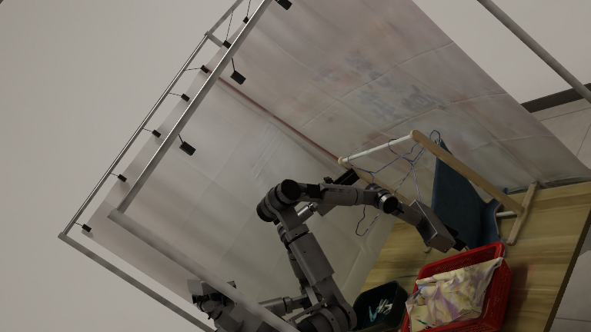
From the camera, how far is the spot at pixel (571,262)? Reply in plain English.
The depth of the spot at pixel (571,262) is 5.8ft.

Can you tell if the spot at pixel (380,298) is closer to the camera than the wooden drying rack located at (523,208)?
no

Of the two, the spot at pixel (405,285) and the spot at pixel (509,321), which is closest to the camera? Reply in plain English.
Out of the spot at pixel (405,285) and the spot at pixel (509,321), closest to the camera is the spot at pixel (509,321).

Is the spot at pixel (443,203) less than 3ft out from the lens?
no

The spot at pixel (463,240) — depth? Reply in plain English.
The picture puts the spot at pixel (463,240) at a depth of 6.7ft.

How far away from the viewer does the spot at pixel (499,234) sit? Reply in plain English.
The spot at pixel (499,234) sits 6.9ft from the camera.

